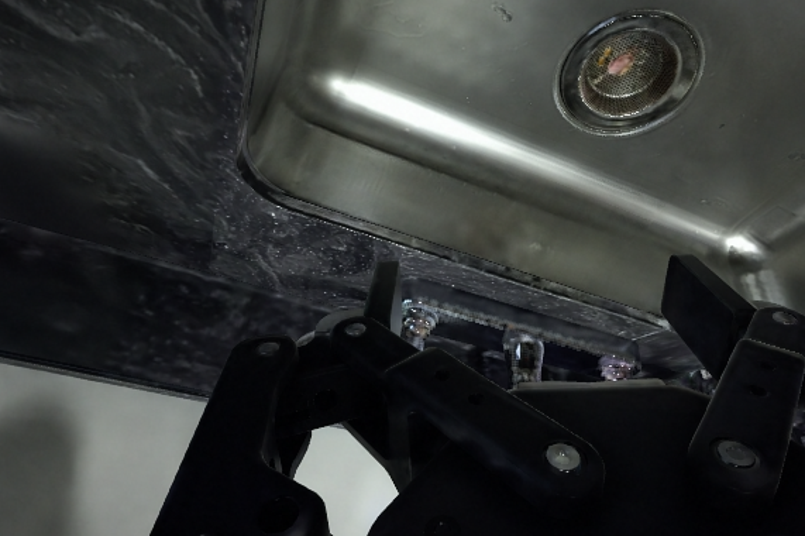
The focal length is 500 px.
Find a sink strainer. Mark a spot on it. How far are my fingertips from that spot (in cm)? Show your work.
Where the fingertips would meet: at (526, 268), depth: about 17.3 cm
Sink strainer: at (604, 93), depth: about 44.8 cm
Ahead = object depth - fingertip depth = 44.8 - 17.3 = 27.5 cm
Right of the fingertips: about 11.4 cm
Down from the fingertips: about -14.9 cm
Total distance = sqrt(ahead^2 + right^2 + down^2) = sqrt(27.5^2 + 11.4^2 + (-14.9)^2) = 33.3 cm
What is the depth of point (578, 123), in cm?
45.8
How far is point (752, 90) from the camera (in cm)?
41.4
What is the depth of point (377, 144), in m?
0.43
